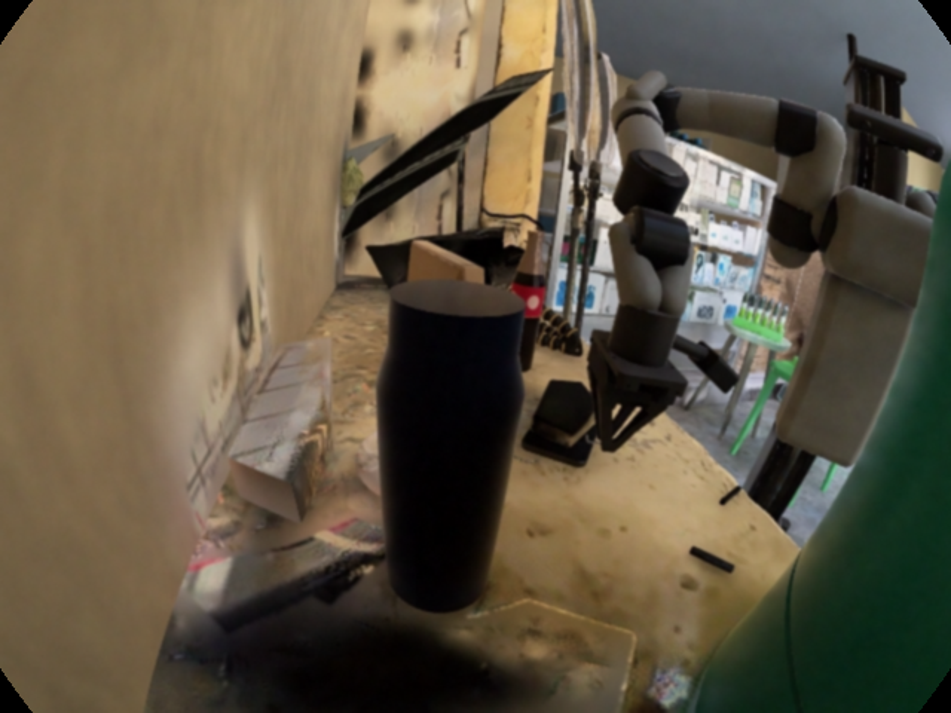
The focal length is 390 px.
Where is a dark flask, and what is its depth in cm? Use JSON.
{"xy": [445, 375], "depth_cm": 16.2}
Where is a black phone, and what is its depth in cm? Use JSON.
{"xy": [580, 453], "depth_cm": 41.1}
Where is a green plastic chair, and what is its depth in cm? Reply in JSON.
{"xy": [788, 369], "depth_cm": 113.4}
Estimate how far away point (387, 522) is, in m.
0.21
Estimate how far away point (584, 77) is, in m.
0.57
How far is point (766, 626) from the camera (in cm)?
13.6
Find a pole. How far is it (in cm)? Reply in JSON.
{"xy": [583, 46], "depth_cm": 52.3}
